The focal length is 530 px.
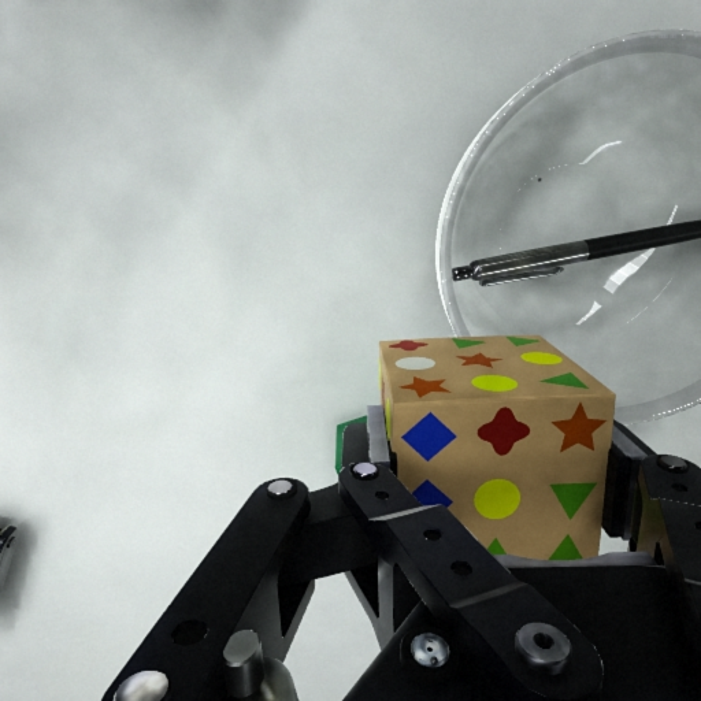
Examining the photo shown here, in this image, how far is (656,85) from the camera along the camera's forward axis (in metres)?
0.22

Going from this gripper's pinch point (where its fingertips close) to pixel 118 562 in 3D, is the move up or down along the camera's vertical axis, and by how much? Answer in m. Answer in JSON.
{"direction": "down", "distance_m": 0.113}

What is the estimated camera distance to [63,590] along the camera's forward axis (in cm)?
35.3

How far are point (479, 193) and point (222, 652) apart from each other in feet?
0.77

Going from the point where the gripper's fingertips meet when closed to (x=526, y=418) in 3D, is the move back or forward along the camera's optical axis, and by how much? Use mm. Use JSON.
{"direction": "back", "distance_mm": 41}

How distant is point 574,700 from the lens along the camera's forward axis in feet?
0.19

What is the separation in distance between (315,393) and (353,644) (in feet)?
0.62

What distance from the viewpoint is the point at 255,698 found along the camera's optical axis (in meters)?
0.07

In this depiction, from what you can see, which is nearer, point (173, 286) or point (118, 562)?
point (173, 286)

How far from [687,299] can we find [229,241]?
0.23 meters

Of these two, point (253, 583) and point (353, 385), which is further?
point (353, 385)

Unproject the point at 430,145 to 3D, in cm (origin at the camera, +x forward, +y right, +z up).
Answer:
(27.2, 4.1, 10.5)

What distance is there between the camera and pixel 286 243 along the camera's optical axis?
28.6 centimetres

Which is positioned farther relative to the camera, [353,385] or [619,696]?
[353,385]

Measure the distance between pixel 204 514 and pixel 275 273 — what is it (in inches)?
6.35

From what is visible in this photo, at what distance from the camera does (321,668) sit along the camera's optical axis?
1.231 feet

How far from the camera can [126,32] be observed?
255 mm

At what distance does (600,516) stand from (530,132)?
0.19m

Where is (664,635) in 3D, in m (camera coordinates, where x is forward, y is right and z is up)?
(0.075, 0.044, -0.040)

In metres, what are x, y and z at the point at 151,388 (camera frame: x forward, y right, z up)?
(0.310, -0.116, -0.022)

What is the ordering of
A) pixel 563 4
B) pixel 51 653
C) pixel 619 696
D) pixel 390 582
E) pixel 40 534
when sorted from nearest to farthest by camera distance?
pixel 619 696
pixel 390 582
pixel 563 4
pixel 40 534
pixel 51 653

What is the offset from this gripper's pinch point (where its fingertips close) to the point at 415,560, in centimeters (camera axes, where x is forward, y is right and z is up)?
(-8.4, -2.7, -0.8)

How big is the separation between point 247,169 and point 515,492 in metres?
0.21

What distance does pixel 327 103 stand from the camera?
0.871 ft

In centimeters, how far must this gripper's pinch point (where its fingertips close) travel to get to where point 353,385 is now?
14.9

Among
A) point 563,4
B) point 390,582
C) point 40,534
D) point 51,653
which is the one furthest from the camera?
point 51,653

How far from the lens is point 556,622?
6.8 cm
